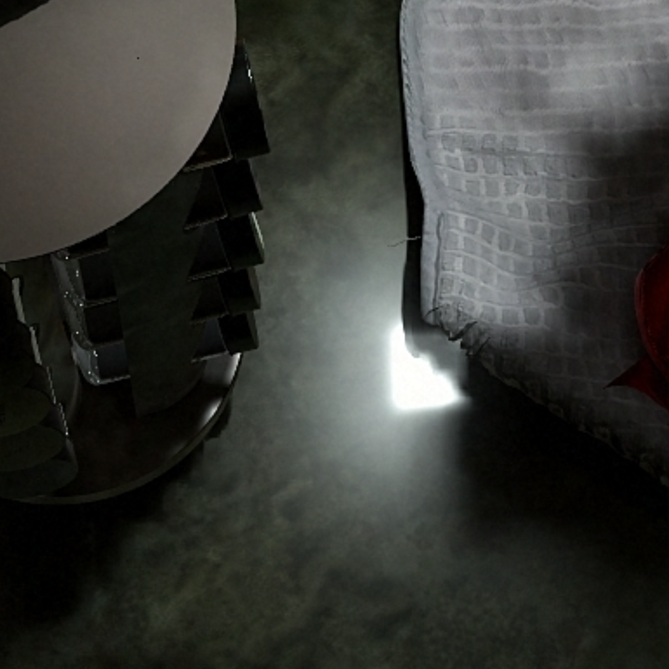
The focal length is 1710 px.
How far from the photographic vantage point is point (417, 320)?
924 mm

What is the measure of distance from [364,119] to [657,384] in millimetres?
222

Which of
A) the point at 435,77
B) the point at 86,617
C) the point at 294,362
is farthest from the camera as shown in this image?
the point at 435,77

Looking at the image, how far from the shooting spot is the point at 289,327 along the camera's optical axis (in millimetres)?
917

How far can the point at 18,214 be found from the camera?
1.857 ft

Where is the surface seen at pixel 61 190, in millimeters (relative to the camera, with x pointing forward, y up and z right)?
(569, 48, -91)

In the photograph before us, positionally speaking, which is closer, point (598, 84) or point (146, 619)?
point (146, 619)

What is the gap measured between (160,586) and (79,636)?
0.048 m

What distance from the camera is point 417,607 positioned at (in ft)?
2.861

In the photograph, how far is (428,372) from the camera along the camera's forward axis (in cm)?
91.5

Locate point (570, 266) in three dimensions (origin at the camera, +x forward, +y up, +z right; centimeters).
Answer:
(91.4, 3.6, 12.6)

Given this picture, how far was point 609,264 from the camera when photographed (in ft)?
3.015

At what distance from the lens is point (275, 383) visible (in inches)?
35.65

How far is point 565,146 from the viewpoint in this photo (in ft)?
3.149

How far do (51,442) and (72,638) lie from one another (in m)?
0.141

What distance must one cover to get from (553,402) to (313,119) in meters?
0.215

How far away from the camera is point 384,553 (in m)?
0.880

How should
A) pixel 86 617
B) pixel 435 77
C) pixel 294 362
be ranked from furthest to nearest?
pixel 435 77, pixel 294 362, pixel 86 617

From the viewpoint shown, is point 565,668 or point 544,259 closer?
point 565,668

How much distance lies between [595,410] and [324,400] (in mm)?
142

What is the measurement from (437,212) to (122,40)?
0.348 metres

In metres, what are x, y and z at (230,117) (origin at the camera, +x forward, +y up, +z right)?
(0.610, 0.078, -0.037)
